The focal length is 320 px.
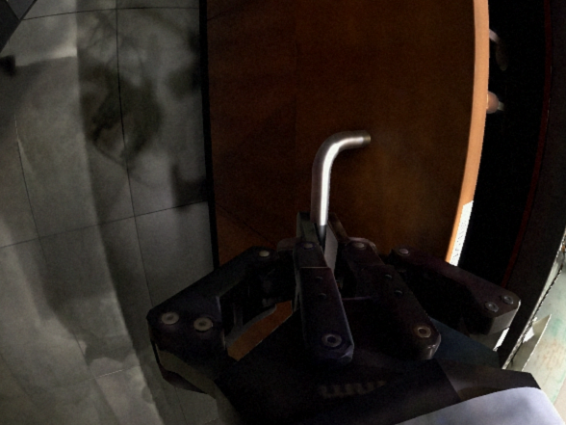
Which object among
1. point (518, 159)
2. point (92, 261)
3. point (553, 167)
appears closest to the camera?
point (553, 167)

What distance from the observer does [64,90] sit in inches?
25.88

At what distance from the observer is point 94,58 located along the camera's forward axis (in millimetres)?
677

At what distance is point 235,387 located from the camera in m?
0.069

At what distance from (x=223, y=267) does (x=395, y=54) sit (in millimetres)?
120

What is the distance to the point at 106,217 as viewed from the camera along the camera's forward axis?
0.840 metres

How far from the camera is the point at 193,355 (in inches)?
3.25

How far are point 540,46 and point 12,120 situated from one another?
1186mm

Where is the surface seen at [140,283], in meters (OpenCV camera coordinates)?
(-0.466, 0.237, 0.971)

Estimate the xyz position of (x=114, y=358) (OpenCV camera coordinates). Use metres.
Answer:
(-0.612, 0.547, 0.992)

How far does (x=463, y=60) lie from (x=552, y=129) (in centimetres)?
19.6

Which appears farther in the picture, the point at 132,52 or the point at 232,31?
the point at 132,52

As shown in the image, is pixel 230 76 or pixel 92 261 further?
pixel 92 261

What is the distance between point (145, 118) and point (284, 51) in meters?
0.492

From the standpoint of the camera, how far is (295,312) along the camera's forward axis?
0.097m

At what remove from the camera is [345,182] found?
181mm

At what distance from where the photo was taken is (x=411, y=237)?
15.0 cm

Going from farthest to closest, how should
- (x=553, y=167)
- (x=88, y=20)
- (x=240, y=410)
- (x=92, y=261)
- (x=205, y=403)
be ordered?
1. (x=205, y=403)
2. (x=92, y=261)
3. (x=88, y=20)
4. (x=553, y=167)
5. (x=240, y=410)

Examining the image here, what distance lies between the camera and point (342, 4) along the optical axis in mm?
146

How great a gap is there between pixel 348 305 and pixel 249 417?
5.1 cm

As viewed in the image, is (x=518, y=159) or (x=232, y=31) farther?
(x=232, y=31)

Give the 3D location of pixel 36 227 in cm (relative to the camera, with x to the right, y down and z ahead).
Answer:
(-68.8, 4.6, 71.7)

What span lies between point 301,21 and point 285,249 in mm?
138
